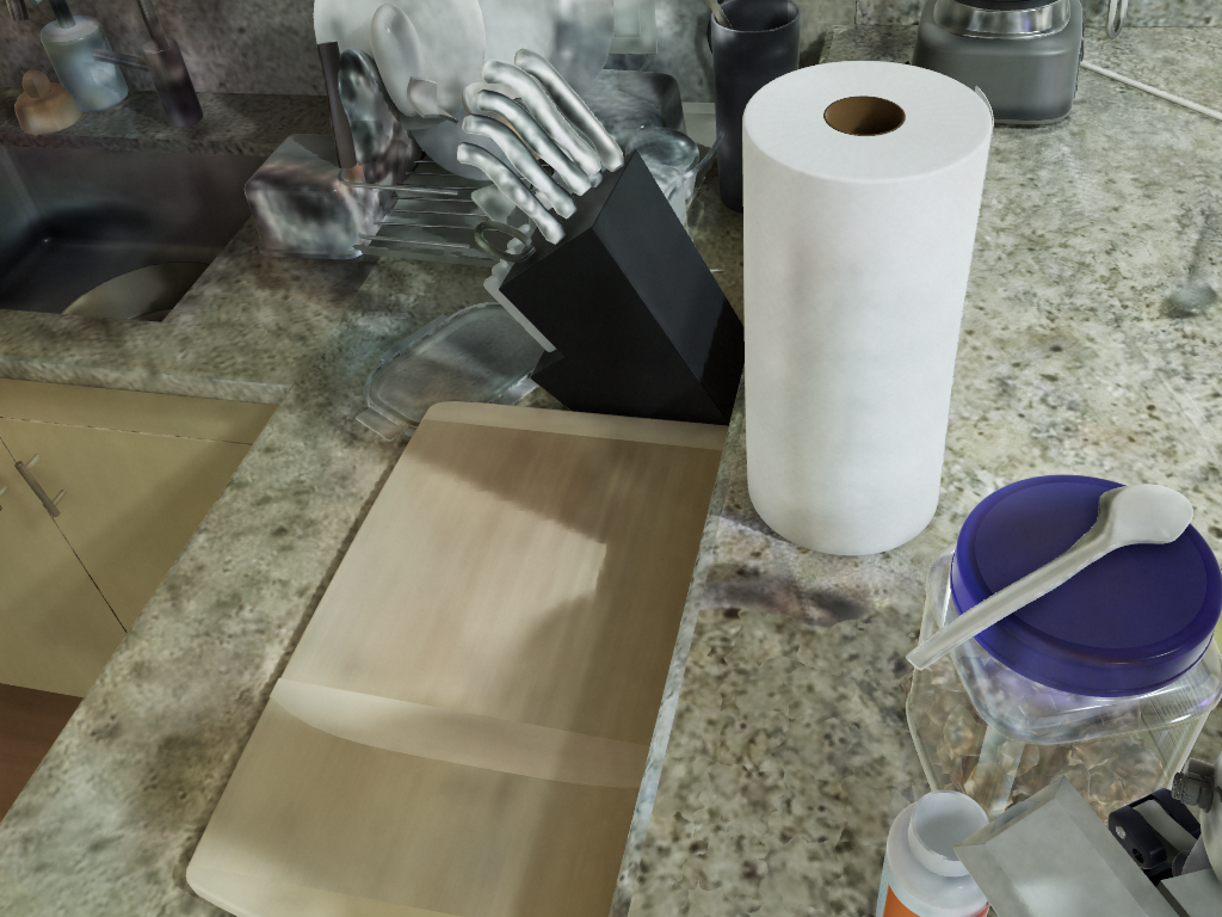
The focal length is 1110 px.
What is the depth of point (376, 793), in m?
0.748
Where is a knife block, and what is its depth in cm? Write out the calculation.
Location: (619, 248)
Edge pixels: (479, 91), (678, 421)
Apparent span = √((678 − 479)² + (421 − 91)²) = 385 px
Real span ≈ 32.4 cm
Distance from the camera = focal length × real span ÷ apparent span = 1110 × 32.4 ÷ 385 = 93.4 cm
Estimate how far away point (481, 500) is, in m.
0.938
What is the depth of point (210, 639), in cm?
88.1
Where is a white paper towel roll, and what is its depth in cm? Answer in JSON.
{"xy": [849, 158], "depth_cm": 56.3}
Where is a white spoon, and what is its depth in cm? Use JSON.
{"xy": [1130, 521], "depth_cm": 50.2}
